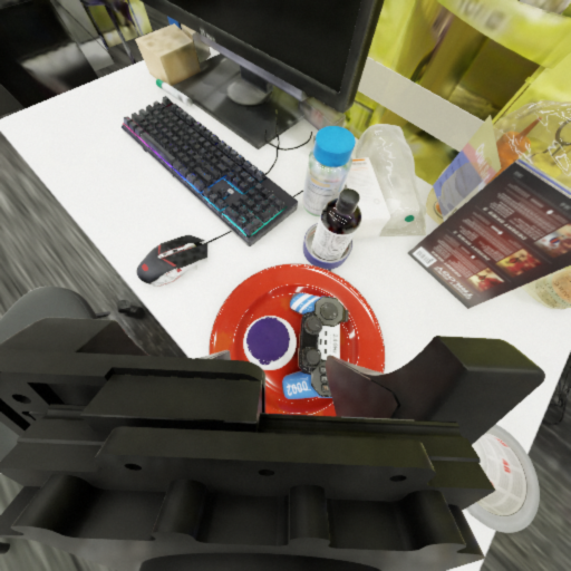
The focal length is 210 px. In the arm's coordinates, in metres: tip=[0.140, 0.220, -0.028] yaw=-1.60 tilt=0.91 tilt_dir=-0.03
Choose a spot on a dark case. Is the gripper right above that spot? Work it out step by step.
Dark case: at (500, 234)
Spot straight below the gripper: (278, 358)
Offset right in the picture: about 0.301 m
Offset up in the picture: about 0.177 m
Picture right, in the arm's axes = (cos(yaw), sin(yaw)) = (cos(-1.60), sin(-1.60)) = (-0.029, -1.000)
Picture up, in the arm's axes = (-sin(yaw), cos(yaw)) = (1.000, -0.029)
Move = offset right * picture right + offset up * picture up = 0.301 * (-0.029, -1.000) + 0.177 * (1.000, -0.029) = (0.168, -0.306) m
New position = tip + move = (0.140, 0.220) + (0.168, -0.306) = (0.308, -0.086) m
Distance to move = sqrt(0.168^2 + (-0.306)^2) = 0.349 m
Lined up (within 0.02 m)? 0.349 >= 0.02, so no
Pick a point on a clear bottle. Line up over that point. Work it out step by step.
Clear bottle: at (319, 185)
Spot straight below the gripper: (278, 358)
Offset right in the picture: about 0.053 m
Offset up in the picture: about 0.275 m
Picture right, in the arm's axes = (cos(yaw), sin(yaw)) = (cos(-1.60), sin(-1.60)) = (-0.029, -1.000)
Picture up, in the arm's axes = (-sin(yaw), cos(yaw)) = (1.000, -0.029)
Move = offset right * picture right + offset up * picture up = 0.053 * (-0.029, -1.000) + 0.275 * (1.000, -0.029) = (0.273, -0.061) m
New position = tip + move = (0.140, 0.220) + (0.273, -0.061) = (0.413, 0.159) m
Distance to move = sqrt(0.273^2 + (-0.061)^2) = 0.280 m
Already lined up (within 0.02 m)? 0.280 >= 0.02, so no
